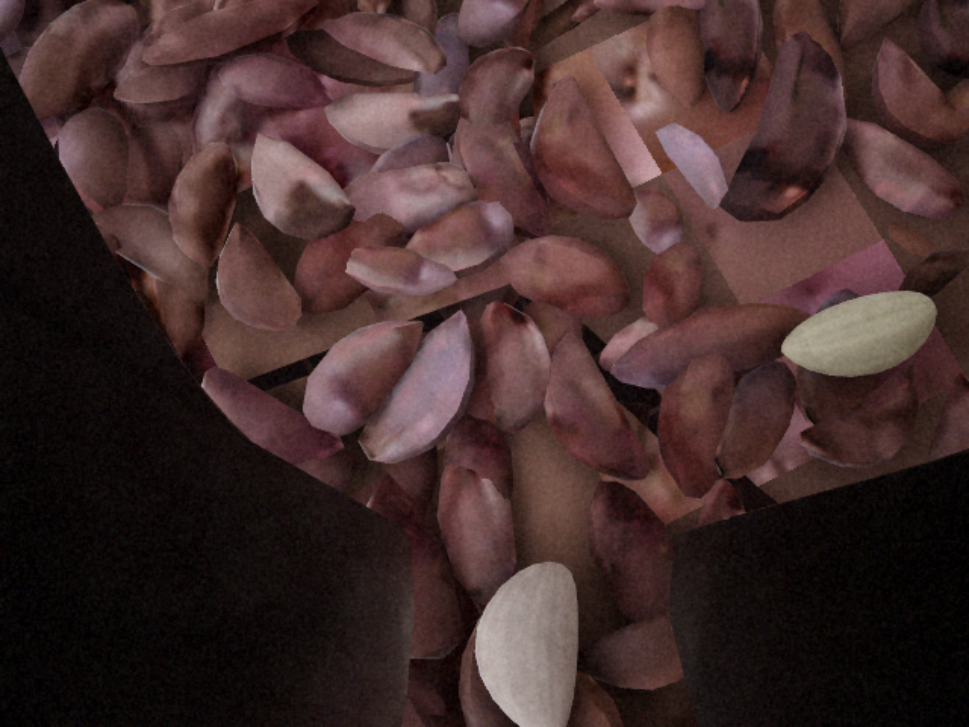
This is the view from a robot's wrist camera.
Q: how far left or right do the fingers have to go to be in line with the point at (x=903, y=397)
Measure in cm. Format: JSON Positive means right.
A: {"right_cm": 5}
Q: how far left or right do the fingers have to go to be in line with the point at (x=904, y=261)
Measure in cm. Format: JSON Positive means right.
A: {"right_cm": 6}
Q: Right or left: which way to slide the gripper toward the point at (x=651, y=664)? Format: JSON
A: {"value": "right"}
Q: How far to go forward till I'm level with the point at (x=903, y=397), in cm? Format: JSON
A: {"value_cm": 3}
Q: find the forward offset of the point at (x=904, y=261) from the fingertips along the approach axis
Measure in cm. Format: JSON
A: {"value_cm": 5}
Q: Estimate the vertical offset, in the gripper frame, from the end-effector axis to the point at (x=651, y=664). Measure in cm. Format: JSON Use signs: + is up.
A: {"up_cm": -2}
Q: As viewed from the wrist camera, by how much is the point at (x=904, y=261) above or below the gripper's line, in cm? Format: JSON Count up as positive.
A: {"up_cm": 2}
